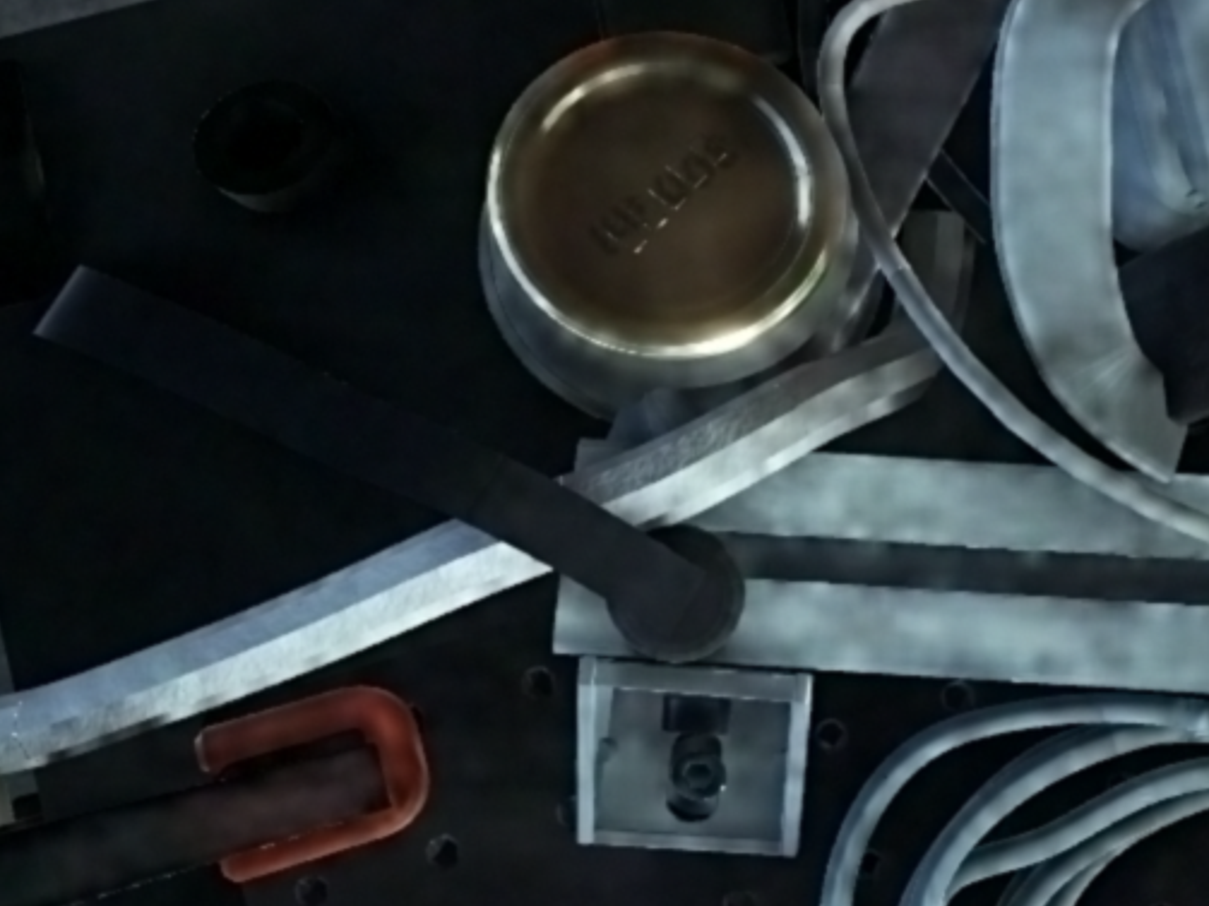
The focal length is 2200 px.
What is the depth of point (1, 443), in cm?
43.6
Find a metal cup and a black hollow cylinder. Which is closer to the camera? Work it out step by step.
Metal cup: at (599, 181), depth ≈ 37.3 cm
Black hollow cylinder: at (304, 181), depth ≈ 43.0 cm
Compare the depths: 37.3 < 43.0
Closer to the camera: metal cup
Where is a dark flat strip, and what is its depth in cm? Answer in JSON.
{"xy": [193, 356], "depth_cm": 40.3}
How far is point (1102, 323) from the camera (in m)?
0.366
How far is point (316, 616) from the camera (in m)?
0.383
